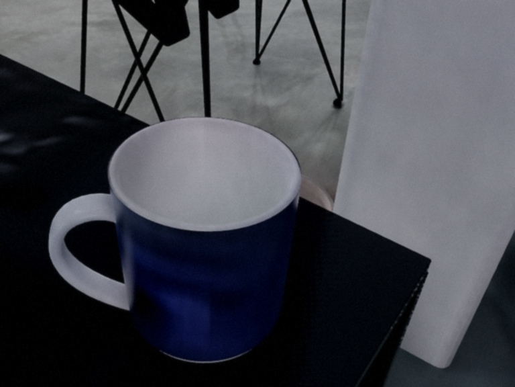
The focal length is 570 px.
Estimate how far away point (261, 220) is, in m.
0.212
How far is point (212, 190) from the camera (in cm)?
28.5
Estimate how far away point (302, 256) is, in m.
0.328
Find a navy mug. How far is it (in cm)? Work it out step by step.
Location: (226, 186)
Opposite edges: (130, 316), (268, 132)
Apparent size = √((268 − 130)² + (316 − 132)²) = 230 px
Real size ≈ 10.4 cm
Depth = focal length × real size ÷ apparent size = 570 × 10.4 ÷ 230 = 25.8 cm
